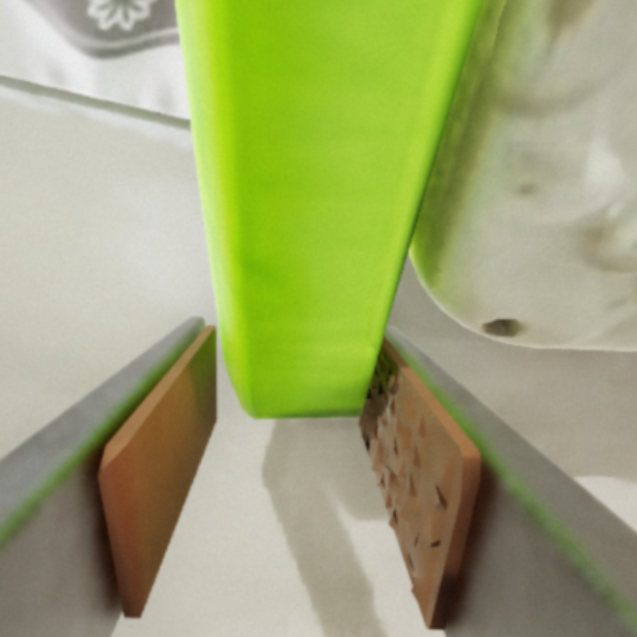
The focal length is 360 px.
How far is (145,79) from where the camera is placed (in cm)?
11.3

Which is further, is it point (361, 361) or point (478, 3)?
point (361, 361)

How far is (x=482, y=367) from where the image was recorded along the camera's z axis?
0.407 ft

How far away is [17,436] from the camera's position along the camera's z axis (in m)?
0.108

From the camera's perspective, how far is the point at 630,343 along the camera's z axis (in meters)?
0.073

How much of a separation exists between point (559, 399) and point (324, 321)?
4.42 inches

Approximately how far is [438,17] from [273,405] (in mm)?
55

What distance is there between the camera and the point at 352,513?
118 mm

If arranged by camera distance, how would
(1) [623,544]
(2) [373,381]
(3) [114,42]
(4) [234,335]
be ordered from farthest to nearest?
(3) [114,42], (2) [373,381], (4) [234,335], (1) [623,544]

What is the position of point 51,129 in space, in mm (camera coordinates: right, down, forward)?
(-89, -62, 112)

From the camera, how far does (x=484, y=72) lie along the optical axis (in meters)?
0.043

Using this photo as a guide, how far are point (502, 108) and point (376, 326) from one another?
0.030 m

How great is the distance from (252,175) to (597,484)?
0.151 m

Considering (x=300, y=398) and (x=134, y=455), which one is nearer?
(x=134, y=455)

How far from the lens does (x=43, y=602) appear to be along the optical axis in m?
0.027

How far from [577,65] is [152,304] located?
0.369 feet

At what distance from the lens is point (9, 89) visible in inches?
4.35

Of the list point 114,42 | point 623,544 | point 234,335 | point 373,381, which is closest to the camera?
point 623,544

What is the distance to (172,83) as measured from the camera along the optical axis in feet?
0.374

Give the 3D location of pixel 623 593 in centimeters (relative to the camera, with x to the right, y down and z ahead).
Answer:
(1.9, 1.7, 2.4)

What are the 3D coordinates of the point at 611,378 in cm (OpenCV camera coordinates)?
(9.7, 2.0, 12.8)

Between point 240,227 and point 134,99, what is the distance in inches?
4.21

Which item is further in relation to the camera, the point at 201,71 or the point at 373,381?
the point at 373,381
